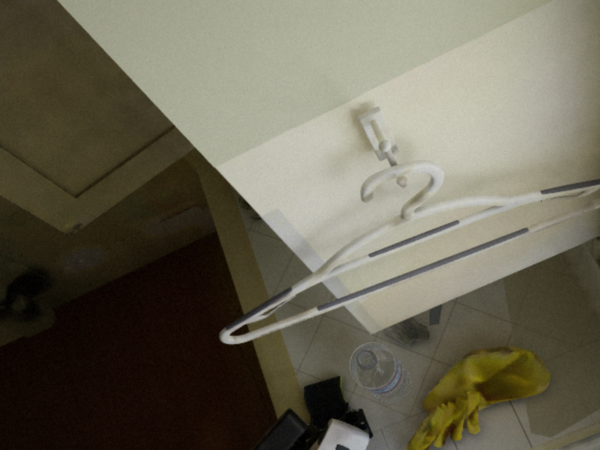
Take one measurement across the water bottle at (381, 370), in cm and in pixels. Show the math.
Real size ≈ 6.9 cm
Edges: (364, 388), (395, 357)
Apparent size = sqrt((395 - 364)^2 + (388 - 357)^2) = 44 px
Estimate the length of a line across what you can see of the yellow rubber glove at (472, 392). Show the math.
Real size ≈ 21.2 cm
Edges: (420, 425), (535, 353)
Apparent size = sqrt((535 - 420)^2 + (425 - 353)^2) = 136 px
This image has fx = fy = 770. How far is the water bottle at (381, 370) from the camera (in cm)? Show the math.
Depth = focal length * real size / apparent size = 770 * 6.9 / 44 = 120.8 cm
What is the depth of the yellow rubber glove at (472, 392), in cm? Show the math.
Depth = focal length * real size / apparent size = 770 * 21.2 / 136 = 120.0 cm
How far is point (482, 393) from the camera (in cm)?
124.2
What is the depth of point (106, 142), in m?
1.14
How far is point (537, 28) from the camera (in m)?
0.55
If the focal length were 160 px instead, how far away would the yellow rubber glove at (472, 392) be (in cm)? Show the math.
Depth = focal length * real size / apparent size = 160 * 21.2 / 136 = 24.9 cm
